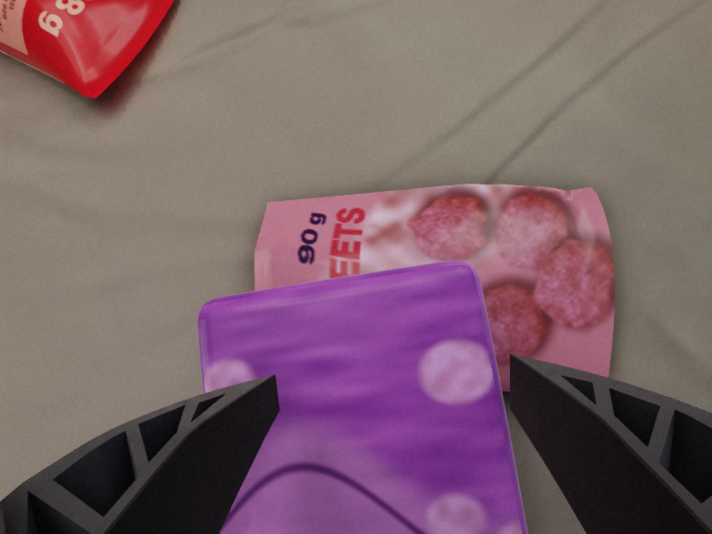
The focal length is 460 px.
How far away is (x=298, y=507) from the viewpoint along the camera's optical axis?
142 mm

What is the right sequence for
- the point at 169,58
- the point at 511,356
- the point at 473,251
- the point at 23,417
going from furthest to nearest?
1. the point at 169,58
2. the point at 23,417
3. the point at 473,251
4. the point at 511,356

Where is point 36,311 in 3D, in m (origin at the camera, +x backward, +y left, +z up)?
(-0.266, 0.186, -0.026)

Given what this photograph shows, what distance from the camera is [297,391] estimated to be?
0.147 metres

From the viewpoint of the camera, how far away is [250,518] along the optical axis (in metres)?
0.143

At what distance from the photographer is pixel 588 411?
82 mm

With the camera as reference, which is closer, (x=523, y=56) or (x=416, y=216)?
(x=416, y=216)

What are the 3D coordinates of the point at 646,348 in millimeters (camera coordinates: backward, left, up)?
(-219, -139, -39)

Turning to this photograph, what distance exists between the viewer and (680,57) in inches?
10.64

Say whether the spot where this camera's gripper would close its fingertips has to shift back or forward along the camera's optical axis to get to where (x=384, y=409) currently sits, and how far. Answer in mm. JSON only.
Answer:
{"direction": "forward", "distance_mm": 21}

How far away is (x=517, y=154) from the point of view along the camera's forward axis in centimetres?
26.2

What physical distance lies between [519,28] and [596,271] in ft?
0.568

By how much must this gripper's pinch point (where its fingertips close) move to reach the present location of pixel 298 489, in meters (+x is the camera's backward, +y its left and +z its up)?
(-0.020, 0.027, -0.037)

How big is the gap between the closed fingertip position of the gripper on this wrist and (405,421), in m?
0.026

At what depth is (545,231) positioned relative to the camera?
0.221 metres

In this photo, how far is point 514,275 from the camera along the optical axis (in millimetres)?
213

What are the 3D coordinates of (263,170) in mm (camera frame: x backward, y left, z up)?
(-280, 56, 59)

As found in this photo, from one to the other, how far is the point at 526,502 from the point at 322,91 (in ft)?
0.838

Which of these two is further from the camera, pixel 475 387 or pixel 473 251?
pixel 473 251

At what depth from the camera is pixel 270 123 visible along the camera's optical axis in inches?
11.45

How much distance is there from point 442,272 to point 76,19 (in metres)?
0.308

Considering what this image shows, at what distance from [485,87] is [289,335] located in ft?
0.693

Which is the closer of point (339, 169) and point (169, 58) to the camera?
point (339, 169)

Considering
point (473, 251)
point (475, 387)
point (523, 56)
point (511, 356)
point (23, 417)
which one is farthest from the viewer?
point (523, 56)

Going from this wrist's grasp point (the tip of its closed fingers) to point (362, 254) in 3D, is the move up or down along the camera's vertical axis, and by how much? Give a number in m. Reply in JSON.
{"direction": "up", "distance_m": 0.038}

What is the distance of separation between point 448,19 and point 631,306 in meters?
0.211

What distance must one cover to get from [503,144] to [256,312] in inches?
7.30
